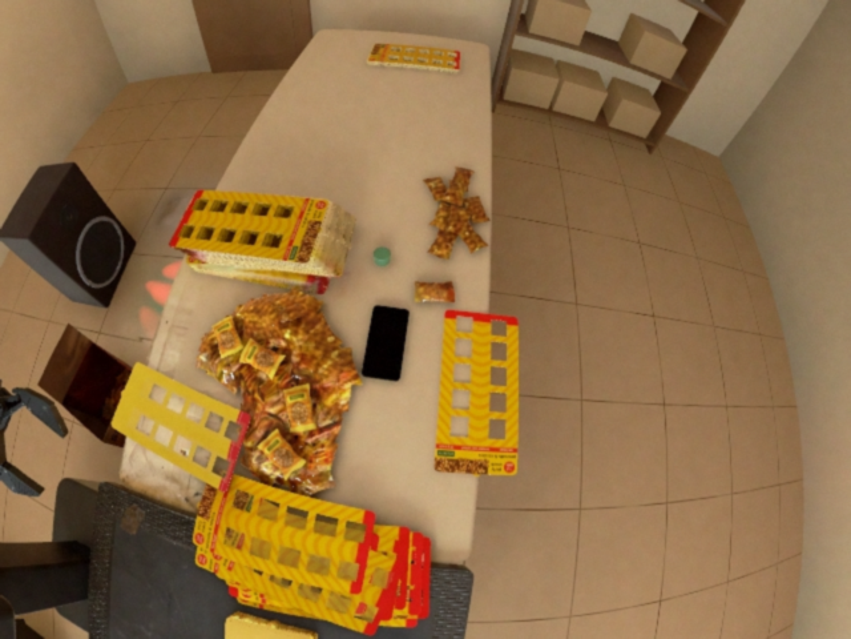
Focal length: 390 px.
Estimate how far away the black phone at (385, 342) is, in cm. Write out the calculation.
Real size ≈ 15.3 cm
Edge pixels: (380, 379), (390, 307)
Apparent size = sqrt((390 - 380)^2 + (379 - 307)^2) = 73 px
Distance = focal length * real size / apparent size = 390 * 15.3 / 73 = 81.7 cm
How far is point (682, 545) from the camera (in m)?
1.285
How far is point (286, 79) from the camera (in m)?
1.154
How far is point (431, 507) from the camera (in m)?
0.665
